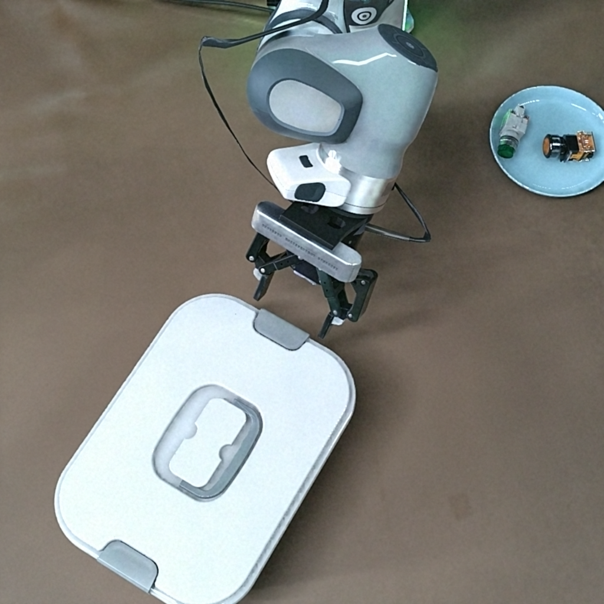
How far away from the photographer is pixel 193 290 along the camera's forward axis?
4.232 ft

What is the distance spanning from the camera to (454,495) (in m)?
1.19

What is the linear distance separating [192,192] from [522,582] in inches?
26.69

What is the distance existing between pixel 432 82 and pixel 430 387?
1.518ft

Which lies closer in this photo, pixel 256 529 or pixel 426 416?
pixel 256 529

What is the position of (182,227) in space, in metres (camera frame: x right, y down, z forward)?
(-0.166, -0.104, 1.325)

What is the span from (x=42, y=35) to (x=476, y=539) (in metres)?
0.96

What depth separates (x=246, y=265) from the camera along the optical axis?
1.31 meters

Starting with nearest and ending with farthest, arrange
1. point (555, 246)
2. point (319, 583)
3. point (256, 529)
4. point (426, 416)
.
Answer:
point (256, 529) → point (319, 583) → point (426, 416) → point (555, 246)

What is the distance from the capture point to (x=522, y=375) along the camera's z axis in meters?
1.26

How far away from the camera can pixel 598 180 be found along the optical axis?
1.35 meters

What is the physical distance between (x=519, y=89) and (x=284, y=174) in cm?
60.9

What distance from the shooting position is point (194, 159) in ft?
4.48

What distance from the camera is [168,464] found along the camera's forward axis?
3.447ft

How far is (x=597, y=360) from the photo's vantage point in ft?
4.15

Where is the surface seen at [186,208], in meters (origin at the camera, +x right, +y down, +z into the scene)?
(-0.162, -0.131, 1.336)

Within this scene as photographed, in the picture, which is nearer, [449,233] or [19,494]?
[19,494]
